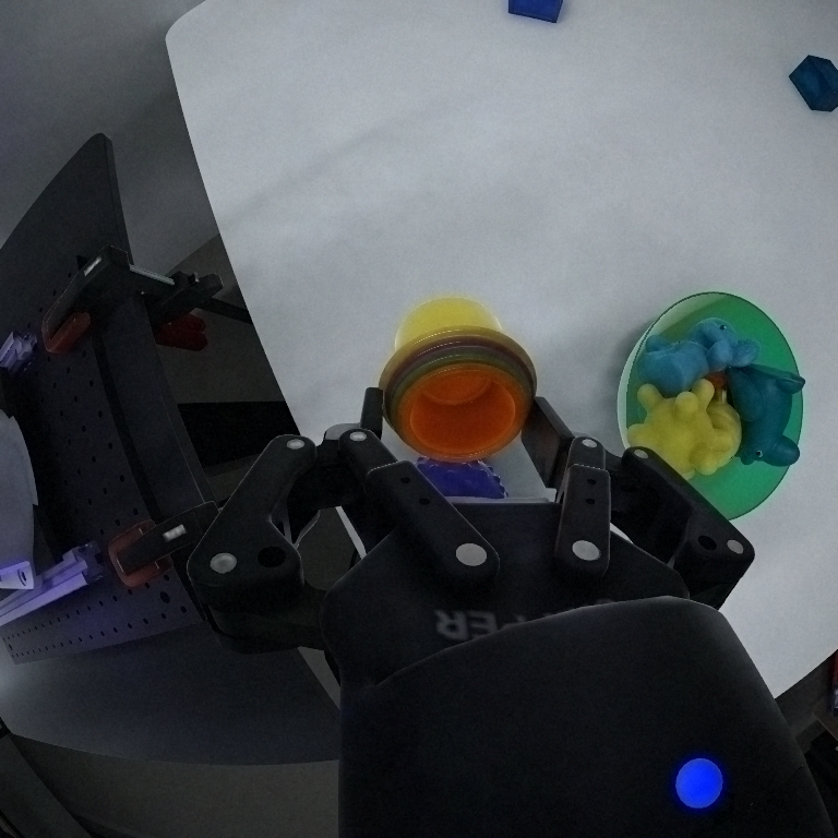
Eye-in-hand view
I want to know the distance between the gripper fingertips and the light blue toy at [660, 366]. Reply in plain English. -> roughly 148 mm
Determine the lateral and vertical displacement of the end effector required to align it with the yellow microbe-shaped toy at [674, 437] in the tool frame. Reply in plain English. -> Aligning the claw with the yellow microbe-shaped toy at [674, 437] in the gripper frame takes 132 mm to the right and 29 mm down.
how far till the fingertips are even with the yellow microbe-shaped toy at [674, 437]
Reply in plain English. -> Around 12 mm to go.
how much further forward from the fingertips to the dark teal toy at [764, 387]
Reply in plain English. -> I'd say 19 mm.
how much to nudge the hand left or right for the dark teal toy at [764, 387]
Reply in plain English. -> Close to 210 mm to the right.
